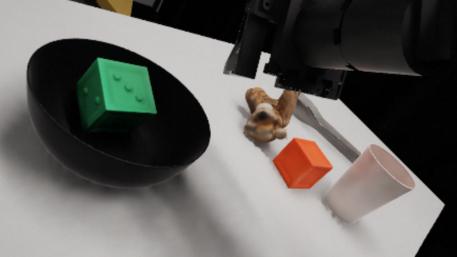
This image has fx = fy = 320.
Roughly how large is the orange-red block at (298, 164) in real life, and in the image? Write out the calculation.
Real span ≈ 7.8 cm
Edges: (282, 178), (319, 147)
Apparent span = √((319 - 282)² + (178 - 147)²) = 48 px
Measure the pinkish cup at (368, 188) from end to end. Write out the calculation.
Real span ≈ 12.9 cm
Edges: (339, 219), (397, 160)
Apparent span = √((397 - 339)² + (219 - 160)²) = 83 px
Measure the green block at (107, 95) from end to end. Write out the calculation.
Real span ≈ 7.7 cm
Edges: (77, 95), (152, 95)
Apparent span = 152 - 77 = 75 px
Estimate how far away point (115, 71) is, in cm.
30.8
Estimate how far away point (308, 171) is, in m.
0.452
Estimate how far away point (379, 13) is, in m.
0.190
